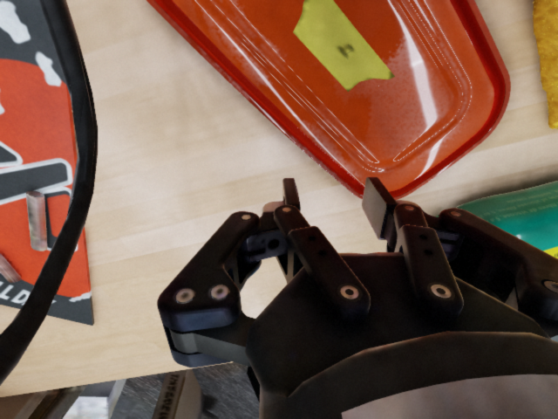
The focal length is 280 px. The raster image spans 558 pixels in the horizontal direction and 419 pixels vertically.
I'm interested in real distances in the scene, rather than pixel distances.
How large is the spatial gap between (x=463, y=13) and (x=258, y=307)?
0.963 feet

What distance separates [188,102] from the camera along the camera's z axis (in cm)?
18.4

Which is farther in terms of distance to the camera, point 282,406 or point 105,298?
point 105,298

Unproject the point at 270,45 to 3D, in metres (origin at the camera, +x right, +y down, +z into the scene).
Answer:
(-0.005, -0.091, 0.154)

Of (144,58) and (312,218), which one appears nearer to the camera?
(144,58)

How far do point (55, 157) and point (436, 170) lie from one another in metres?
0.277

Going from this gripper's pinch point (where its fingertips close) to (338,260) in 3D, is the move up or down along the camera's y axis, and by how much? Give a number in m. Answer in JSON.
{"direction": "down", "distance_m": 0.028}

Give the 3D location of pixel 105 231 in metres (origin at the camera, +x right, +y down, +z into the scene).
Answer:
(-0.153, 0.020, 0.244)

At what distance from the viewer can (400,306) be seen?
8.1cm

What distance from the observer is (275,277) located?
10.98 inches

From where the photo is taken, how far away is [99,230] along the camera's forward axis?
243mm

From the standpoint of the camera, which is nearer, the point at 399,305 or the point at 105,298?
the point at 399,305

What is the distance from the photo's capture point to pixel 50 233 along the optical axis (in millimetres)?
239

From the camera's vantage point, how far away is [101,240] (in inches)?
9.84

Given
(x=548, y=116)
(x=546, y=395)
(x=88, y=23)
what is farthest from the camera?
(x=548, y=116)

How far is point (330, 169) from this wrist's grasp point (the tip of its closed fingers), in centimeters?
3.1

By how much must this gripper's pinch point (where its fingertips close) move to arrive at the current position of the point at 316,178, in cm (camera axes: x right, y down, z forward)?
(-0.2, -1.2, 4.2)

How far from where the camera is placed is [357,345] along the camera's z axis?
0.070 meters

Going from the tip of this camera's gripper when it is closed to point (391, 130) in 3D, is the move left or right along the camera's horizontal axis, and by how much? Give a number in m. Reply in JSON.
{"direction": "right", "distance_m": 0.043}

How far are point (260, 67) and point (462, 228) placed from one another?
133 millimetres

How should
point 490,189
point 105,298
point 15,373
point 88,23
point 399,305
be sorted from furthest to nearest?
1. point 15,373
2. point 105,298
3. point 490,189
4. point 88,23
5. point 399,305

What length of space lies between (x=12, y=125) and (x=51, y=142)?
0.078 ft

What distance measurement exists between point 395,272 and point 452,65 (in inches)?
5.51

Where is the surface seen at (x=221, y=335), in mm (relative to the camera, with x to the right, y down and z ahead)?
(-17, 37, 81)

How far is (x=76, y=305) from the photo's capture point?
0.962 feet

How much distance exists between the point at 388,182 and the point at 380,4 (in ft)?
0.359

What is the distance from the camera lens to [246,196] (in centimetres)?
22.5
